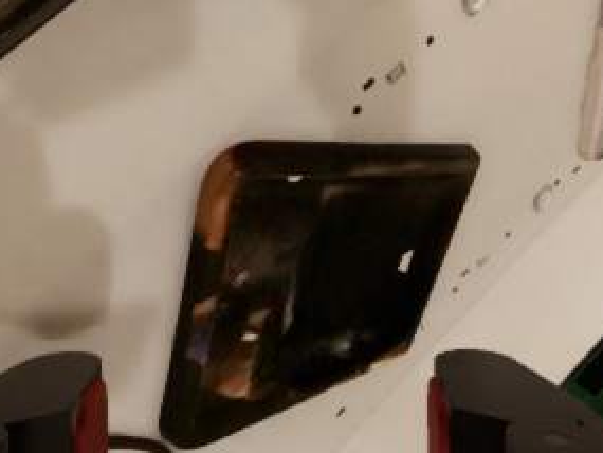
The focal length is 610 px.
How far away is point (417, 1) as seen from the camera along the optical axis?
0.859ft

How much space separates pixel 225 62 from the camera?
0.214 metres

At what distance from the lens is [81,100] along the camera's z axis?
182 millimetres

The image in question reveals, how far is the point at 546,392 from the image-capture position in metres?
0.168

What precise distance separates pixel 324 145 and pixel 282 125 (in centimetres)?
2.3

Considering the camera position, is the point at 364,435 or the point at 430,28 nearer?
the point at 430,28

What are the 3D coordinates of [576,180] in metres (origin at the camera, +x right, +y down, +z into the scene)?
(0.182, -0.031, 0.404)

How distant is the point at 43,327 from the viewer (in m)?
0.238

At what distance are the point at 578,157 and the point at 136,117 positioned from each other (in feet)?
0.988

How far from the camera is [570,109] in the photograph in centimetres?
35.9

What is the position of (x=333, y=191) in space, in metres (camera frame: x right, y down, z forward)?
(0.015, -0.017, 0.285)

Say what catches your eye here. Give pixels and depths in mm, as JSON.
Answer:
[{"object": "black tray", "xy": [276, 346], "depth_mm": 313}, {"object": "screwdriver", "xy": [595, 121], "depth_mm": 358}]

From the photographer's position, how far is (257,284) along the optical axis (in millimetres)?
286

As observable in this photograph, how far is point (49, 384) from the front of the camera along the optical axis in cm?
17.5

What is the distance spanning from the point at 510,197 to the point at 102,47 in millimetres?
269

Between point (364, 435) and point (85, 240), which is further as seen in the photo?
point (364, 435)

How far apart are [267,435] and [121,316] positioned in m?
0.132

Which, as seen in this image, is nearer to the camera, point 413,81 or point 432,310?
point 413,81
